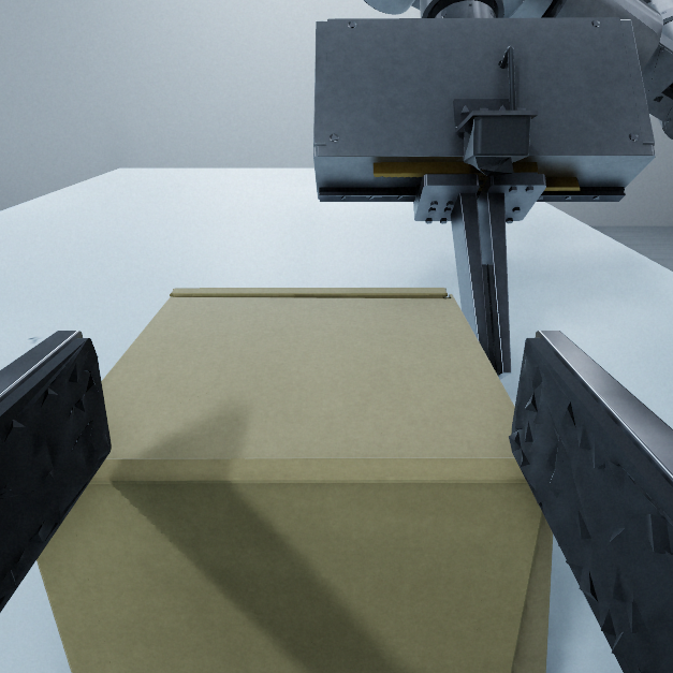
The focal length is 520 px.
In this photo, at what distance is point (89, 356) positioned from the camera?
85 mm

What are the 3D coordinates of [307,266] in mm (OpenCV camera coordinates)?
(-27, -64, 479)

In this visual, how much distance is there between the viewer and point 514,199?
0.850 ft

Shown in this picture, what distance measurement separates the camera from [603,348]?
0.328 m

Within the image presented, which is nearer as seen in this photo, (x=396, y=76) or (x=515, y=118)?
(x=515, y=118)

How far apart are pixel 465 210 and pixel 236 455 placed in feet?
0.612

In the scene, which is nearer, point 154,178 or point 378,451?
point 378,451

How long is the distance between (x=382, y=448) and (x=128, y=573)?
0.188 feet

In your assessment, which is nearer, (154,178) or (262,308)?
(262,308)

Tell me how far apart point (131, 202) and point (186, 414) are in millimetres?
715

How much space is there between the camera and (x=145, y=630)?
0.116m

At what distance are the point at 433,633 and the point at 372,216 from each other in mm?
592

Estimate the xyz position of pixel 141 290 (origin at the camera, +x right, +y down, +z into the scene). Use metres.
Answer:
(-0.158, -0.038, 0.425)

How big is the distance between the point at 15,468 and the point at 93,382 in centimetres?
2.1

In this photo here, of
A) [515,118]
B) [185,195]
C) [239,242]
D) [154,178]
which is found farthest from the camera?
[154,178]

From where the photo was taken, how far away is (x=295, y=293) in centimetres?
18.6

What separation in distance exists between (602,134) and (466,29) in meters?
0.089

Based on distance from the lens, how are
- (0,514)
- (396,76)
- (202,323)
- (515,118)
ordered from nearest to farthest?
(0,514) < (202,323) < (515,118) < (396,76)

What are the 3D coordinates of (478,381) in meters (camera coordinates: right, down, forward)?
(0.036, 0.011, 0.133)

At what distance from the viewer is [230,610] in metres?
0.113

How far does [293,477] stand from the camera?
99 mm

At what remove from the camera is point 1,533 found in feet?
0.210

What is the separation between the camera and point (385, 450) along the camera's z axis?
0.108m
